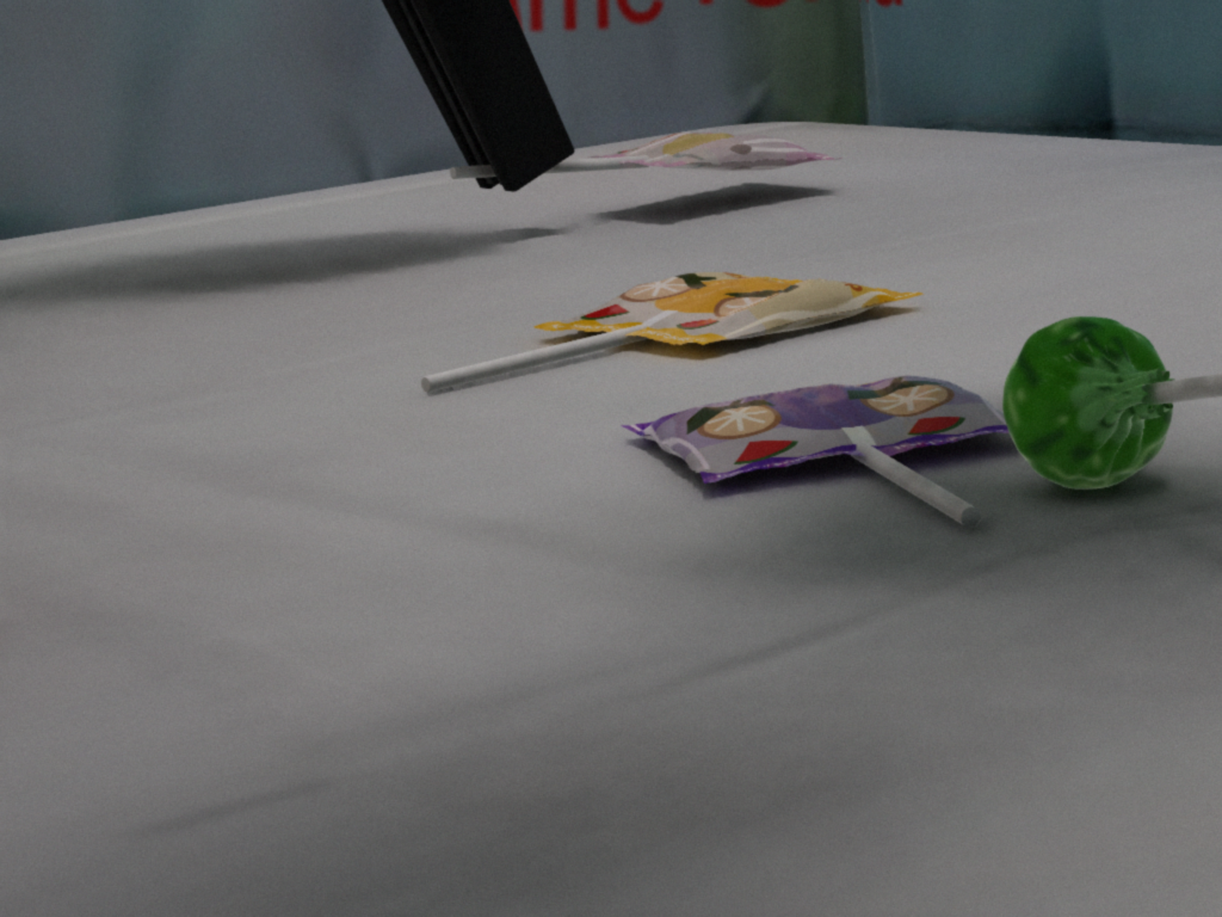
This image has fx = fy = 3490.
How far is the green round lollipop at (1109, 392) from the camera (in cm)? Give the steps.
Physical size: about 2.7 cm
Edges: (1063, 486), (1140, 333)
Size in the image = sqrt((1140 - 1063)^2 + (486 - 333)^2) = 171 px
Depth = focal length * physical size / size in the image = 3490 * 2.7 / 171 = 55.1 cm
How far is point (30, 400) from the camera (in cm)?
73.4
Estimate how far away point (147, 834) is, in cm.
41.0
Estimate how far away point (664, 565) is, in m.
0.52
